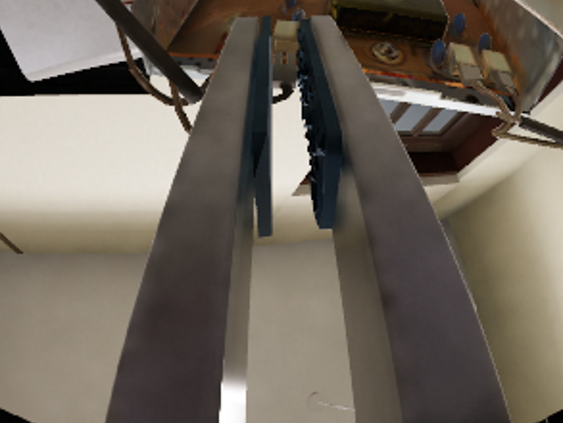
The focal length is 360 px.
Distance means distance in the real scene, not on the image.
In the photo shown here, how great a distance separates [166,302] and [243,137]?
0.024m

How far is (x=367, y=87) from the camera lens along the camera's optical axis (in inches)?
2.06

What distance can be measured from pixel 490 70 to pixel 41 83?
0.543 metres

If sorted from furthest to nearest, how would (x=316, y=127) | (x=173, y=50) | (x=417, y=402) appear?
(x=173, y=50) > (x=316, y=127) > (x=417, y=402)

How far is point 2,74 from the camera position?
38.5 cm

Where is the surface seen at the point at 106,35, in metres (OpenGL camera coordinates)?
(-0.107, 0.103, -0.183)

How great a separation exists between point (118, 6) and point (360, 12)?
0.080 meters

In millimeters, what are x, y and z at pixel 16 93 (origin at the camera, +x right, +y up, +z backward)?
(-387, 155, -407)

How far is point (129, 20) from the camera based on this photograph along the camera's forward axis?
0.066m

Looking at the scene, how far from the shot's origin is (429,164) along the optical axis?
1509mm

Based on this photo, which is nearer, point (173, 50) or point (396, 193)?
point (396, 193)

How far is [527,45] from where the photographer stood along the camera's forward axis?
0.094m

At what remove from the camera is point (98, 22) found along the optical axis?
0.173 m

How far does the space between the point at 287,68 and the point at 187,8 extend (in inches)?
2.38

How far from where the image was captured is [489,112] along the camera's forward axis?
10.2 centimetres

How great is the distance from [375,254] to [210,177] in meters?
0.019

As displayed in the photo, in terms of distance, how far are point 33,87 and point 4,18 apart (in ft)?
1.109

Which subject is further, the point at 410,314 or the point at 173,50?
the point at 173,50

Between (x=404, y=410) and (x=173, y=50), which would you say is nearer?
(x=404, y=410)

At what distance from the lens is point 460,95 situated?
0.109m

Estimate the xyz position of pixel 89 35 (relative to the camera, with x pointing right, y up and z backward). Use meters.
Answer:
(-0.118, 0.103, -0.179)

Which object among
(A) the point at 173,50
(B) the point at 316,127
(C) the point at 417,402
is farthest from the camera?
(A) the point at 173,50

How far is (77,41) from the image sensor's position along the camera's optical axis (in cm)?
18.0
